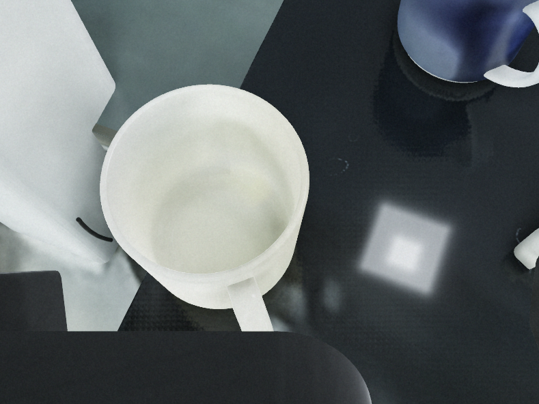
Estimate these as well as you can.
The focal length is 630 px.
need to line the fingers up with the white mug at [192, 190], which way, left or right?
The answer is left.
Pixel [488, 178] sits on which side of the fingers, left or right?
Right!
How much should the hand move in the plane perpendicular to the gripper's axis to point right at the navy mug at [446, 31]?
79 millimeters to the right and 44 millimeters up in the end effector's frame.
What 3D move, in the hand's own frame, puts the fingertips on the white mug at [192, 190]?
The hand-frame displacement from the fingertips to the white mug at [192, 190] is 56 millimeters to the left, 40 millimeters down and 221 millimeters forward.
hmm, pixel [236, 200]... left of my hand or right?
It's left for pixel [236, 200].
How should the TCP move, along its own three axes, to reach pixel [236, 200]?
Measured from the fingertips in the tool frame, pixel [236, 200] lies 32 millimeters to the left, 45 millimeters down and 219 millimeters forward.
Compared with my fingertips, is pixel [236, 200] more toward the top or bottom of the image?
Pixel [236, 200] is nearer the top of the image than the fingertips.
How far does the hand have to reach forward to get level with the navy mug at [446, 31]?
Approximately 231 millimeters.
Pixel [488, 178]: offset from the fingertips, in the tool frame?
The hand-frame displacement from the fingertips to pixel [488, 178] is 110 millimeters to the right, 37 millimeters down and 238 millimeters forward.
